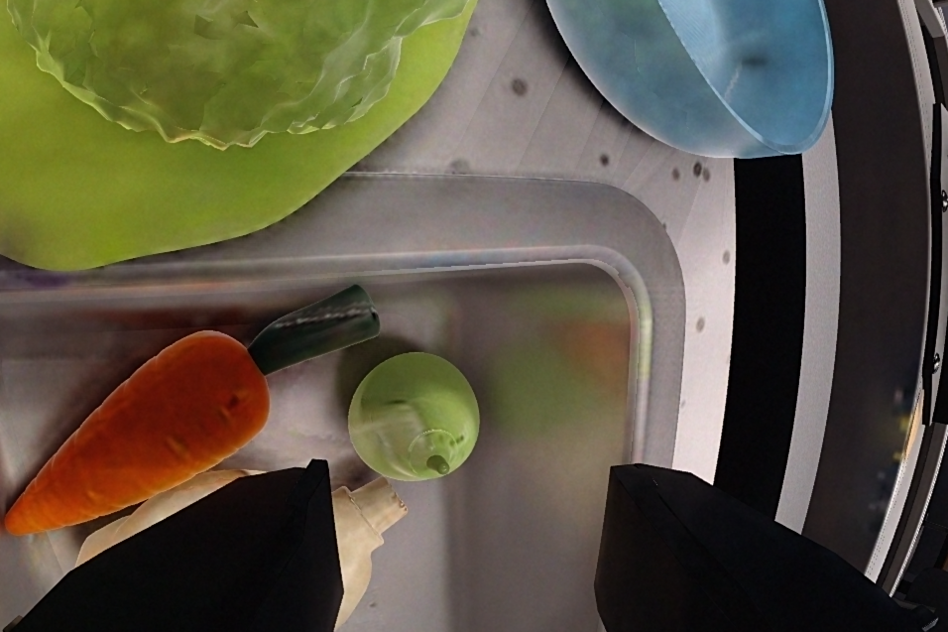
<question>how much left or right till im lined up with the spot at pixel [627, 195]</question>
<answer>1.2 inches right.</answer>
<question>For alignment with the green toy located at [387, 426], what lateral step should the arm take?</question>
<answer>0.7 inches left.</answer>
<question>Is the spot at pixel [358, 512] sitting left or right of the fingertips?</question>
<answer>Left.</answer>
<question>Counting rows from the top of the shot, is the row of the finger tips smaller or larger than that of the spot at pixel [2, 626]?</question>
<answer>Smaller.</answer>
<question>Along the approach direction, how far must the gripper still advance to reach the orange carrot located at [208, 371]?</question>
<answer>1.1 inches.</answer>
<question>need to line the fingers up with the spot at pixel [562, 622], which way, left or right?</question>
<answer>Right.</answer>
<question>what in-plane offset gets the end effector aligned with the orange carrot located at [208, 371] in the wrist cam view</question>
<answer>2.1 inches left and 0.7 inches up.</answer>
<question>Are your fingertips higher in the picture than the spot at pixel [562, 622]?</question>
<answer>Yes.</answer>
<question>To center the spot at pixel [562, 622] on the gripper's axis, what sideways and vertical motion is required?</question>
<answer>1.0 inches right and 2.4 inches down.</answer>
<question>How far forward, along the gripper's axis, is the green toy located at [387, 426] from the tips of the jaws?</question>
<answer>1.6 inches.</answer>
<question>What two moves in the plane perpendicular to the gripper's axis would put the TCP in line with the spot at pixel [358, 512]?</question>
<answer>1.1 inches left and 1.0 inches down.</answer>
